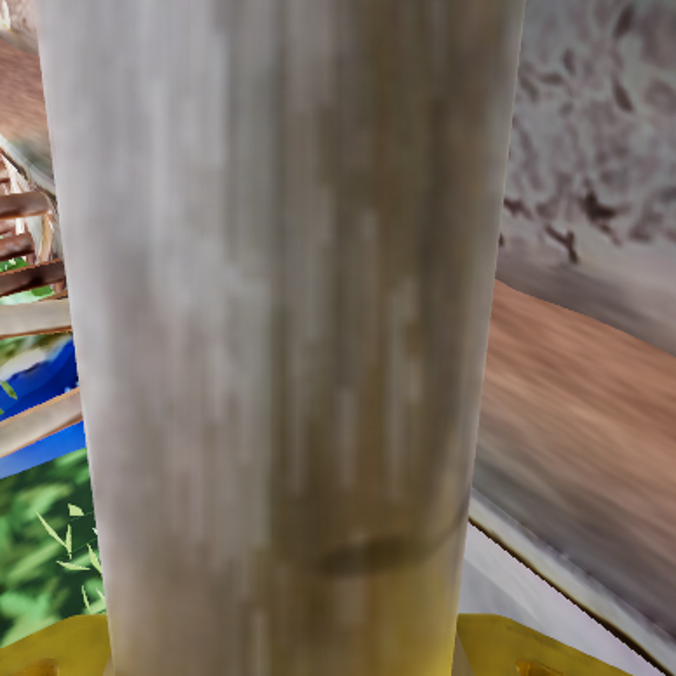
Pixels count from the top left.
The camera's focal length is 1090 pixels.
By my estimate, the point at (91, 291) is 6.1 centimetres from the camera.
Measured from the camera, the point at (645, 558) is 16.9 centimetres away.
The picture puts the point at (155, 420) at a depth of 6.2 centimetres.
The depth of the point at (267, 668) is 7.1 centimetres.
